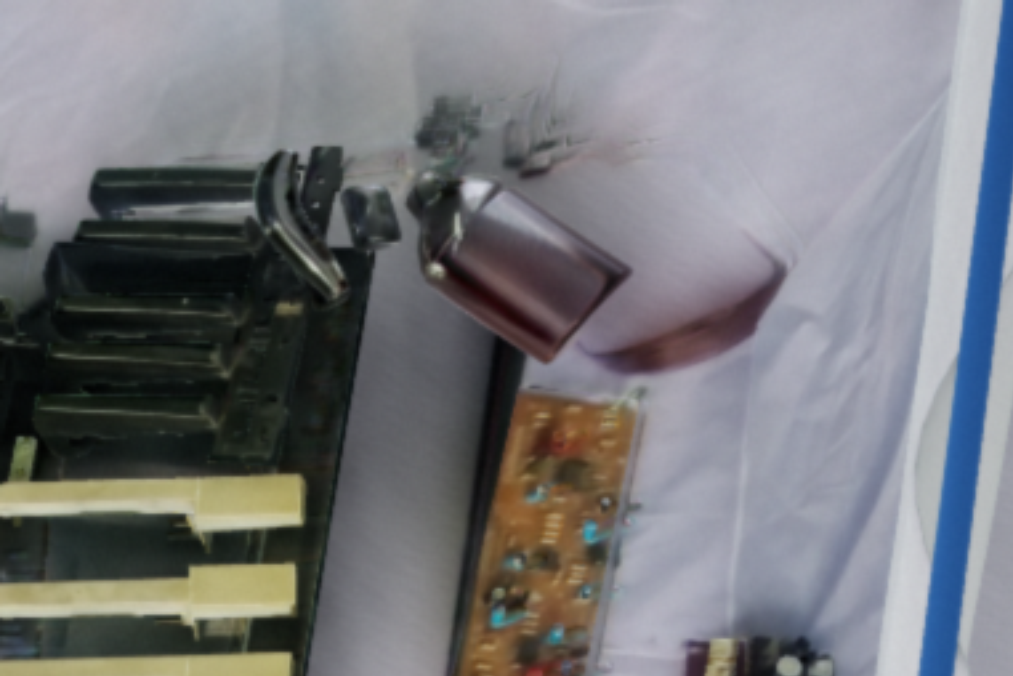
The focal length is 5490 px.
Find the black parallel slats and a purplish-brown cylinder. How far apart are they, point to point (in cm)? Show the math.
Black parallel slats: at (237, 184), depth ≈ 254.1 cm
Purplish-brown cylinder: at (503, 248), depth ≈ 251.2 cm
Gap in the image plane ≈ 12.8 cm
Depth gap = 254.1 - 251.2 = 2.9 cm
Straight-line distance = √(gap in the image plane² + depth gap²) = √(12.8² + 2.9²) = 13.1 cm
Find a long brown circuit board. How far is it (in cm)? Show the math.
Location: (533, 600)
Edge pixels: (476, 574), (597, 601)
Size in the image = √((597 - 476)² + (601 - 574)²) = 124 px
Real size ≈ 5.7 cm
Depth = focal length · real size / size in the image = 5490 · 5.7 / 124 = 252.4 cm
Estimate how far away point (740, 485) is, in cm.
254.3
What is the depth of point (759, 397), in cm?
256.1
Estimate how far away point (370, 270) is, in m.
2.52
